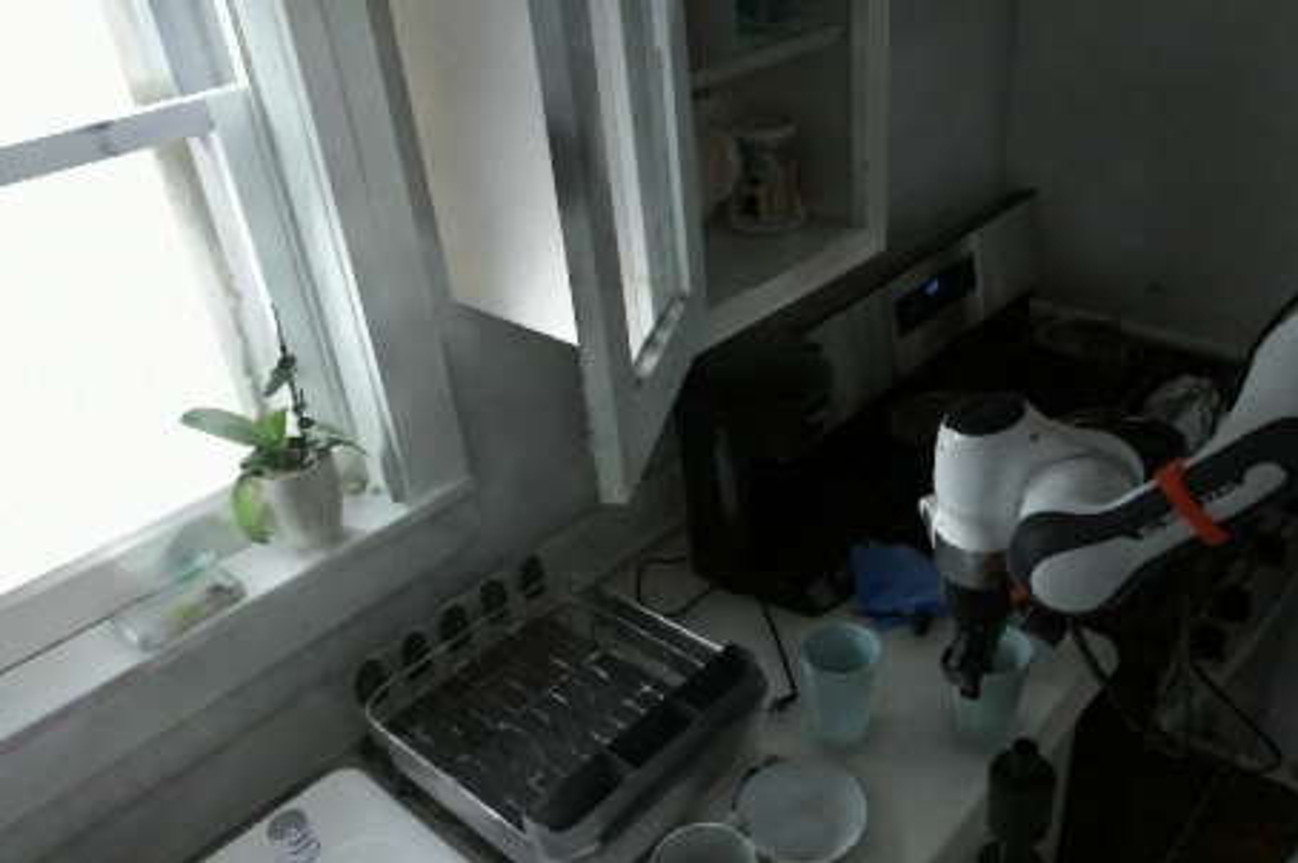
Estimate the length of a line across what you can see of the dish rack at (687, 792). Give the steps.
Physical span ≈ 32.6 cm
Opposite edges: (449, 808), (654, 614)
Apparent span = √((654 − 449)² + (808 − 614)²) = 282 px
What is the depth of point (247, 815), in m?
1.24
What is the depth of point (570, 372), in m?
1.43
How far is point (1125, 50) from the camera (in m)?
1.89
